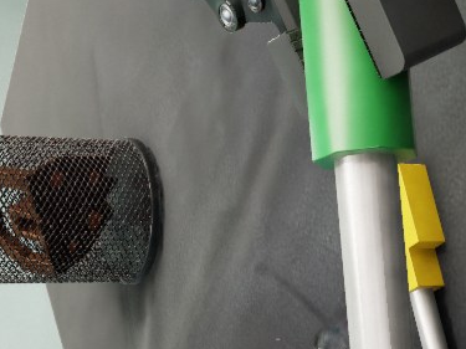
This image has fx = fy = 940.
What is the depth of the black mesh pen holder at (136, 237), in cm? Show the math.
Actual size ≈ 7.8 cm
Opposite edges: (49, 136), (49, 282)
Apparent size = 282 - 136 = 146 px
Distance = focal length * actual size / apparent size = 940 * 7.8 / 146 = 50.2 cm
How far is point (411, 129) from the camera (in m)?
0.182
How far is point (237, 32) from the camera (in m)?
0.438
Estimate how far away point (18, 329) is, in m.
0.975
